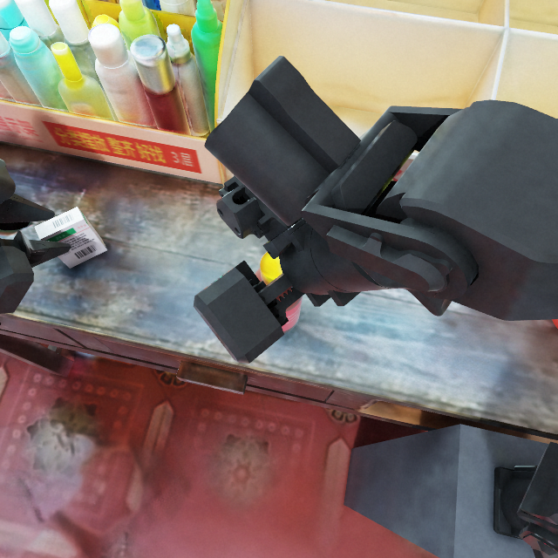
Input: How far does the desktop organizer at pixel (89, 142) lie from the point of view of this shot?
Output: 59.7 centimetres
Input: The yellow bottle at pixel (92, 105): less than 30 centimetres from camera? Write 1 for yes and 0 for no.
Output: 0
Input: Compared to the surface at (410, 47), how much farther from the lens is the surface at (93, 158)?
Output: 9.8 centimetres
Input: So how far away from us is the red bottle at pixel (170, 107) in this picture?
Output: 54.1 centimetres
